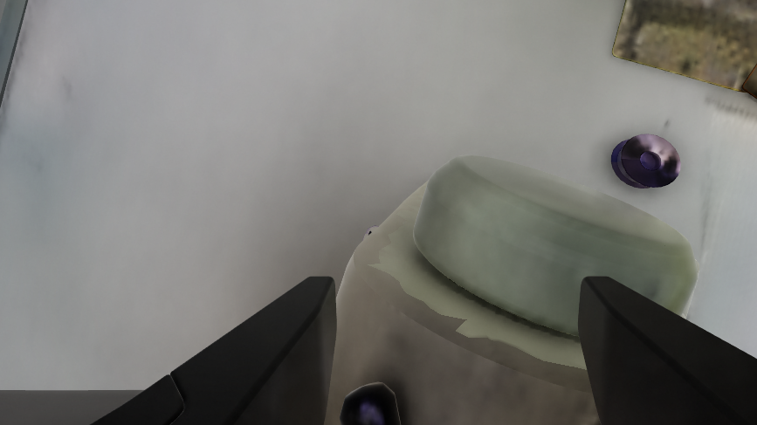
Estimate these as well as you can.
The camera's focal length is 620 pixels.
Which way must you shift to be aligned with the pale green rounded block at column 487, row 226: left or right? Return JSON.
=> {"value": "right"}
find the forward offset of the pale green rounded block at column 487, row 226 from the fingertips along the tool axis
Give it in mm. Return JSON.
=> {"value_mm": 50}
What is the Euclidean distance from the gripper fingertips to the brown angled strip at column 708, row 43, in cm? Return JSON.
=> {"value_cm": 26.9}
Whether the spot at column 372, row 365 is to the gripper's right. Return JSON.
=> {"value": false}
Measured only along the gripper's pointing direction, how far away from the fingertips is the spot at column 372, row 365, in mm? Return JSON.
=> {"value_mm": 33}
